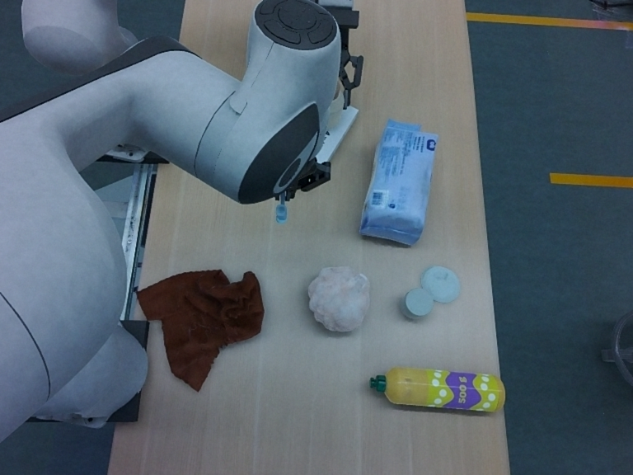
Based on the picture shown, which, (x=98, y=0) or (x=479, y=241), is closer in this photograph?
(x=98, y=0)

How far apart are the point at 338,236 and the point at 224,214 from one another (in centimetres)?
23.6

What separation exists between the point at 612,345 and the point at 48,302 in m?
1.73

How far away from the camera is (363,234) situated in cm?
91.0

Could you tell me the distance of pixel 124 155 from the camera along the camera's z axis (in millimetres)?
909

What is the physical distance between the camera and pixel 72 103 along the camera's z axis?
1.000ft

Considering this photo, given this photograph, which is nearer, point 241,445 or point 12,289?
point 12,289

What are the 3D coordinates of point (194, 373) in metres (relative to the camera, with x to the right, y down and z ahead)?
(-0.218, 0.243, 0.798)

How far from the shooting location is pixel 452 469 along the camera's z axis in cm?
79.1

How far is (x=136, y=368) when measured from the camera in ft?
2.47

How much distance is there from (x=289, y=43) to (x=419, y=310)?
0.60 metres

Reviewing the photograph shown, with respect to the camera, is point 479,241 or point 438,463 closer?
point 438,463

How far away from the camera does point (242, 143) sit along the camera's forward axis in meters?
0.36

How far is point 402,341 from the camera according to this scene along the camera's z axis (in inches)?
33.75

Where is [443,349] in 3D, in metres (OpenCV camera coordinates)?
(0.244, 0.214, 0.859)

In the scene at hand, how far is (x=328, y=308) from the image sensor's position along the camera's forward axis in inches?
31.32

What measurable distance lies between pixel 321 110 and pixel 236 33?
29.73 inches
